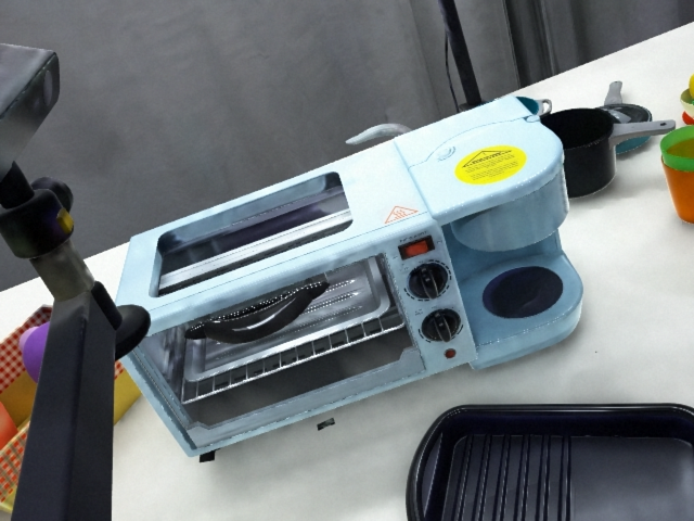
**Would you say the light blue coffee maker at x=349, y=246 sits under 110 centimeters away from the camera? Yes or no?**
yes

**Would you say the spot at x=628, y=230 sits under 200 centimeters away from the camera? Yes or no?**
yes

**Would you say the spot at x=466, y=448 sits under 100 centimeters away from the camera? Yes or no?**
yes

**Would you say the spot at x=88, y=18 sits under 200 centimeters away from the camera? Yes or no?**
yes

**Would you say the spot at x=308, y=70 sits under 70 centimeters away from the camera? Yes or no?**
no

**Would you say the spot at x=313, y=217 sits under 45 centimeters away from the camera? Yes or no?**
no

